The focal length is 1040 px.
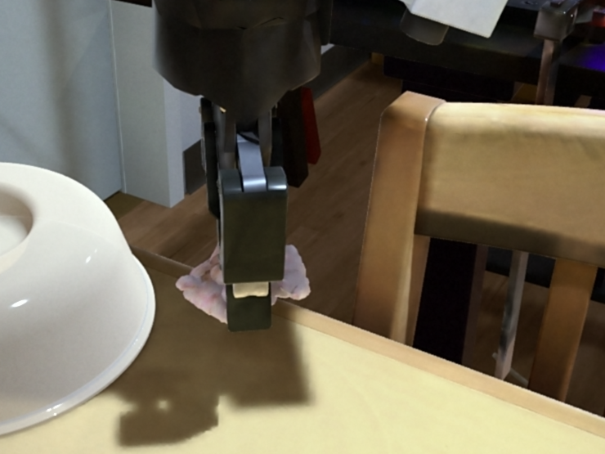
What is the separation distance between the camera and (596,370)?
174.4 cm

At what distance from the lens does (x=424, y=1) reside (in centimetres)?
39.8

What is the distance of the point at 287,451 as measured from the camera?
493mm

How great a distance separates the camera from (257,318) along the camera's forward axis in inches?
19.65

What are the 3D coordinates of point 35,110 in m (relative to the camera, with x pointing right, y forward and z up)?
(-0.491, 1.894, 0.215)

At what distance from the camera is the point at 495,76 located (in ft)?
2.15

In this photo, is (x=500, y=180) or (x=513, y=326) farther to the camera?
(x=513, y=326)

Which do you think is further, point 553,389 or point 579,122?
point 553,389

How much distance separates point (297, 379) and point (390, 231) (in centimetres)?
12.0

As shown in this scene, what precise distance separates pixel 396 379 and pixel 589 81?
22.7 cm

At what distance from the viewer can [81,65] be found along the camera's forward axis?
1.97 metres

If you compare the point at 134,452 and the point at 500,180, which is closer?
the point at 134,452

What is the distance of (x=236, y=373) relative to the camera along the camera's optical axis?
1.770 ft

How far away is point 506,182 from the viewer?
58.2 centimetres

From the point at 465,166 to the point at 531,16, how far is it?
14.8 cm

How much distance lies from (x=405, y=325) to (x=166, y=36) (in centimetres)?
28.5

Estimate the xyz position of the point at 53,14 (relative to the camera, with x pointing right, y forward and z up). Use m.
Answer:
(-0.449, 1.859, 0.384)
